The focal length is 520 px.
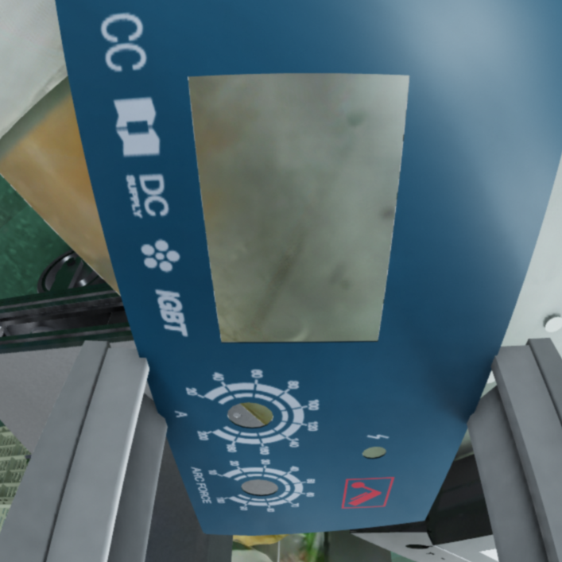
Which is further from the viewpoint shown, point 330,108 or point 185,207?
point 330,108

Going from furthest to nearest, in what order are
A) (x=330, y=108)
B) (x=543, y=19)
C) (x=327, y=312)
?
(x=327, y=312)
(x=330, y=108)
(x=543, y=19)

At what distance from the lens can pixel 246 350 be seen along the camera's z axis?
3.34 inches

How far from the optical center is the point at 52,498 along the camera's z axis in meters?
0.064

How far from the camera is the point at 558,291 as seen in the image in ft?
0.582

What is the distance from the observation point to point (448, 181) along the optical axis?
0.064m

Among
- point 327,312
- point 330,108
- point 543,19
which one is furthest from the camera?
point 327,312

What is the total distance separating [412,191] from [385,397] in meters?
0.043

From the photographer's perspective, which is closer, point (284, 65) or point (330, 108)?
point (284, 65)

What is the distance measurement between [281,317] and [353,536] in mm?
1885

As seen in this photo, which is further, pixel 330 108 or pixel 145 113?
pixel 330 108

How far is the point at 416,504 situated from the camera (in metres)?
0.123

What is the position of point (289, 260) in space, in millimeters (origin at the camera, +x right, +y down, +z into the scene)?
(3, -7, 170)

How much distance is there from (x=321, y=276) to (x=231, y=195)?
4.2 cm

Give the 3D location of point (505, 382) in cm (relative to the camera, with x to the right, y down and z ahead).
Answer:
(3.7, 1.7, 8.1)

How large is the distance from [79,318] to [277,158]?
79.5 centimetres

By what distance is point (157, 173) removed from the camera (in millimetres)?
64

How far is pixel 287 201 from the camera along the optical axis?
0.511 ft

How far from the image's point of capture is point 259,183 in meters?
0.152

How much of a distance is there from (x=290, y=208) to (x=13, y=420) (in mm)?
893

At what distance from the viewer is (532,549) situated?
0.227 feet

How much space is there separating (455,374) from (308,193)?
0.081 metres

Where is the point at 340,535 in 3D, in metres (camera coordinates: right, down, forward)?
(0.224, 0.977, 1.832)
